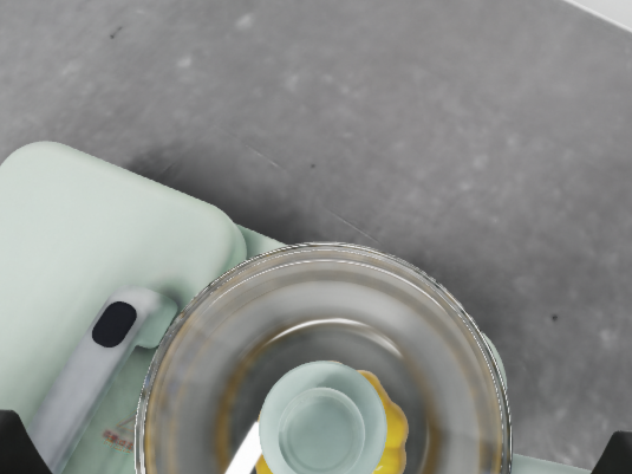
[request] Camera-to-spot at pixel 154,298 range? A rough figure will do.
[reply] 0.26 m.
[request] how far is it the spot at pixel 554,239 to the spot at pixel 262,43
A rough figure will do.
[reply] 0.31 m.
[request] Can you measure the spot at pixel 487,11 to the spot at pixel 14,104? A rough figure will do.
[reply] 0.44 m.
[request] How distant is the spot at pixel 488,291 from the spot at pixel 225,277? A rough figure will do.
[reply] 0.23 m.
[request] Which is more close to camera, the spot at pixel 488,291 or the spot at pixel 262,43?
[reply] The spot at pixel 488,291.
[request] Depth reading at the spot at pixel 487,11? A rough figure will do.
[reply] 0.46 m.
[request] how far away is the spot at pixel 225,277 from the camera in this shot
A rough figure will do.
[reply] 0.22 m.
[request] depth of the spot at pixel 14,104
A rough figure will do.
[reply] 0.44 m.
